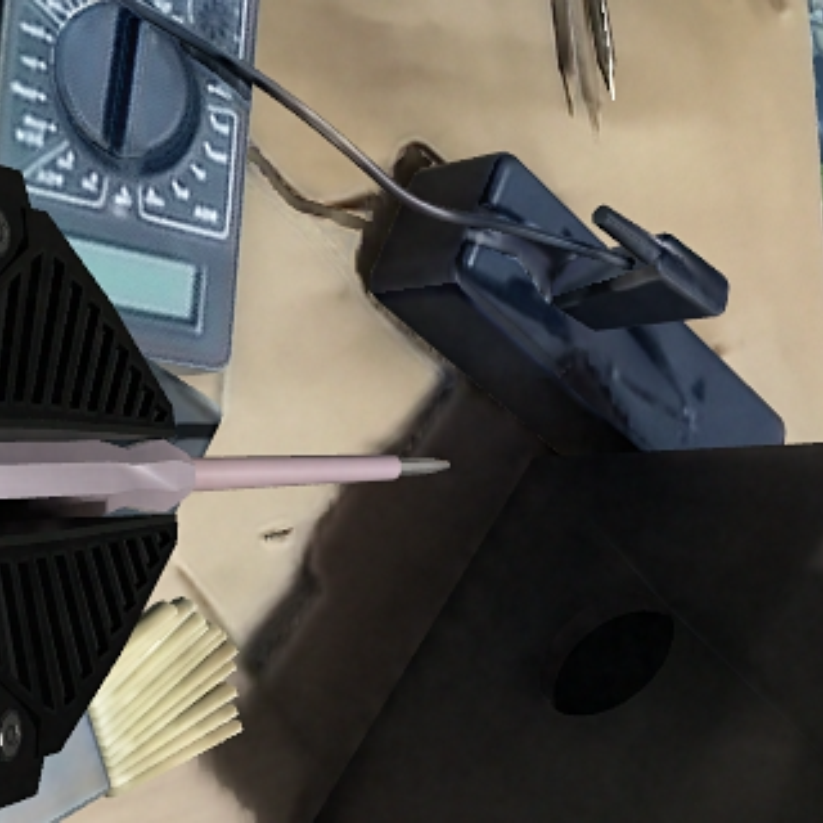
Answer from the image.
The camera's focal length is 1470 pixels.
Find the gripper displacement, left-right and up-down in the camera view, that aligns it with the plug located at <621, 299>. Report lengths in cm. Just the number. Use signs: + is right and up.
[6.0, 4.8]
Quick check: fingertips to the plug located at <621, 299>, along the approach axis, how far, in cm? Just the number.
22.2
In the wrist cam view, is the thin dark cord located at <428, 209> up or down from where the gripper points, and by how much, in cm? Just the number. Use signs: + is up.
6.7
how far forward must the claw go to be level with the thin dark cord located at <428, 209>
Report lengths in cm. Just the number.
17.7
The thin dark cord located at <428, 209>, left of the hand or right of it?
right
